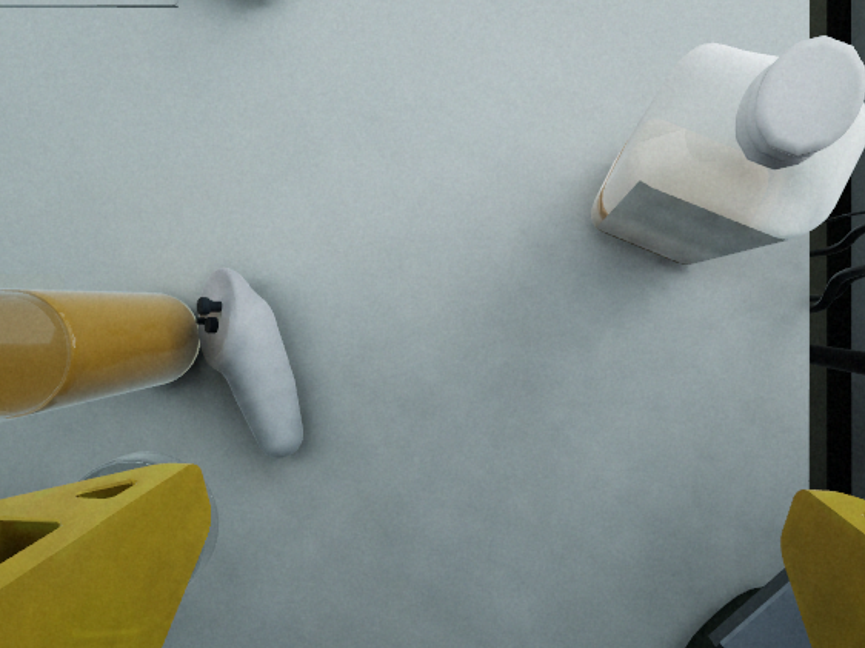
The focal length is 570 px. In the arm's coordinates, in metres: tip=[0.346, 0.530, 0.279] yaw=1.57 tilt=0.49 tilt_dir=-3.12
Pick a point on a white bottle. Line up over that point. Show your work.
White bottle: pixel (704, 137)
Spot straight below the gripper: (502, 348)
Error right in the picture: about 0.074 m
Error up in the picture: about 0.097 m
Picture right, in the arm's axes = (cos(yaw), sin(yaw)) = (cos(1.57), sin(1.57)) = (0.001, 1.000)
Picture up, in the arm's axes = (-sin(yaw), cos(yaw)) = (-1.000, 0.001)
Move = error right * picture right + error up * picture up = 0.074 * (0.001, 1.000) + 0.097 * (-1.000, 0.001) = (-0.097, 0.074) m
Goal = tip + move = (0.346, 0.530) + (-0.097, 0.074) = (0.249, 0.604) m
Distance to move = sqrt((-0.097)^2 + 0.074^2) = 0.122 m
Lined up already (within 0.02 m)? 0.122 >= 0.02, so no
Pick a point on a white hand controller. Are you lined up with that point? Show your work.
White hand controller: pixel (268, 391)
Spot straight below the gripper: (502, 348)
Error right in the picture: about -0.150 m
Error up in the picture: about -0.029 m
Picture right, in the arm's axes = (cos(yaw), sin(yaw)) = (cos(1.57), sin(1.57)) = (0.001, 1.000)
Picture up, in the arm's axes = (-sin(yaw), cos(yaw)) = (-1.000, 0.001)
Move = error right * picture right + error up * picture up = -0.150 * (0.001, 1.000) + (-0.029) * (-1.000, 0.001) = (0.029, -0.150) m
Goal = tip + move = (0.346, 0.530) + (0.029, -0.150) = (0.375, 0.380) m
Distance to move = sqrt(0.029^2 + (-0.150)^2) = 0.153 m
Lined up (within 0.02 m)? 0.153 >= 0.02, so no
